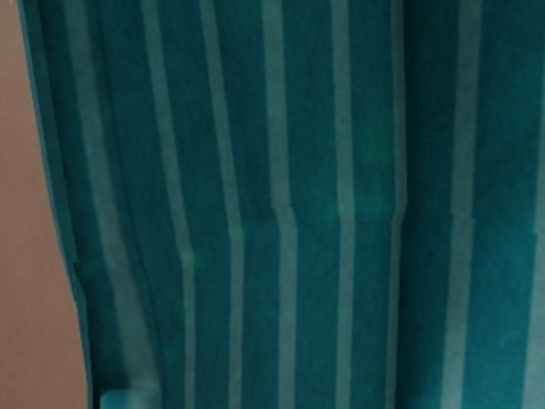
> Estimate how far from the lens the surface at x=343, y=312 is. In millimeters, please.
About 254 millimeters
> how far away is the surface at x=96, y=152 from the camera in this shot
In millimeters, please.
About 161 millimeters
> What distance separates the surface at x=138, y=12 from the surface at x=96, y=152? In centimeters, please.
About 3.3 centimeters
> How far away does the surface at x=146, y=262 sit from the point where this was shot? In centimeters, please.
About 16.9 centimeters
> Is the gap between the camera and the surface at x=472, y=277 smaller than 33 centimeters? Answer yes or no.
Yes
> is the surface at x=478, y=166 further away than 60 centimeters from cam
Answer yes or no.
No
